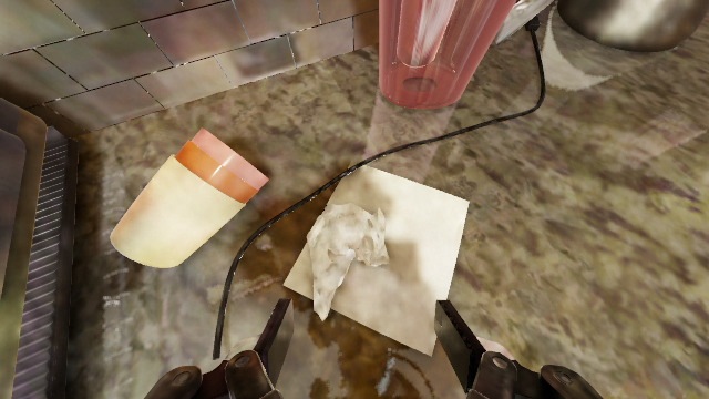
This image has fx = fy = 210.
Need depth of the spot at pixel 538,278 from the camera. 20.8 cm.
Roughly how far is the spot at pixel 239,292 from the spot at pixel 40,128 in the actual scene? The distance is about 28.3 cm.
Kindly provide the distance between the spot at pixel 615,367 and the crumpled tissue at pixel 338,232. 26.0 cm
